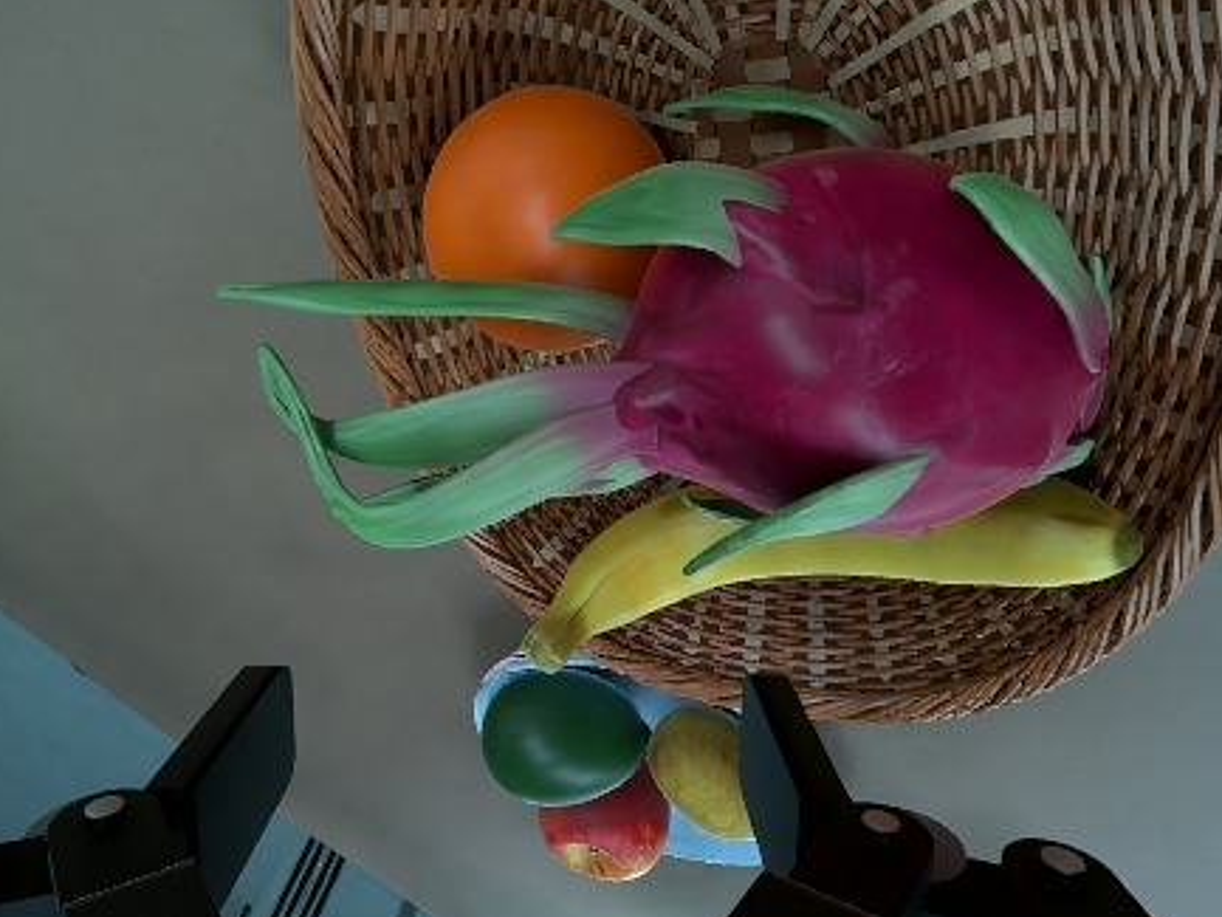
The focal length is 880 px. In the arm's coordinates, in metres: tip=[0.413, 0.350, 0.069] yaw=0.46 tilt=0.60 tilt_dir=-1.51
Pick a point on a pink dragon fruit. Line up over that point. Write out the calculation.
Pink dragon fruit: at (870, 292)
Spot straight below the gripper: (607, 455)
Offset right in the image ≈ 0.050 m
Offset up in the image ≈ 0.044 m
Image right, in the arm's axes = (cos(yaw), sin(yaw)) = (cos(0.46), sin(0.46)) = (0.896, 0.444)
Image up, in the arm's axes = (-sin(yaw), cos(yaw)) = (-0.444, 0.896)
Move = offset right × image right + offset up × image up = 0.050 × (0.896, 0.444) + 0.044 × (-0.444, 0.896) = (0.025, 0.062) m
New position = tip + move = (0.413, 0.350) + (0.025, 0.062) = (0.438, 0.412) m
Length of the move = √(0.025² + 0.062²) = 0.067 m
Lined up already (within 0.02 m)? 0.067 ≥ 0.02, so no
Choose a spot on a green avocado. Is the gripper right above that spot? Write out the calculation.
Green avocado: at (585, 737)
Spot straight below the gripper: (607, 455)
Offset right in the image ≈ -0.015 m
Offset up in the image ≈ -0.249 m
Image right, in the arm's axes = (cos(yaw), sin(yaw)) = (cos(0.46), sin(0.46)) = (0.896, 0.444)
Image up, in the arm's axes = (-sin(yaw), cos(yaw)) = (-0.444, 0.896)
Move = offset right × image right + offset up × image up = -0.015 × (0.896, 0.444) + (-0.249) × (-0.444, 0.896) = (0.097, -0.230) m
New position = tip + move = (0.413, 0.350) + (0.097, -0.230) = (0.510, 0.120) m
Length of the move = √(0.097² + (-0.230)²) = 0.250 m
Lined up (within 0.02 m)? 0.250 ≥ 0.02, so no
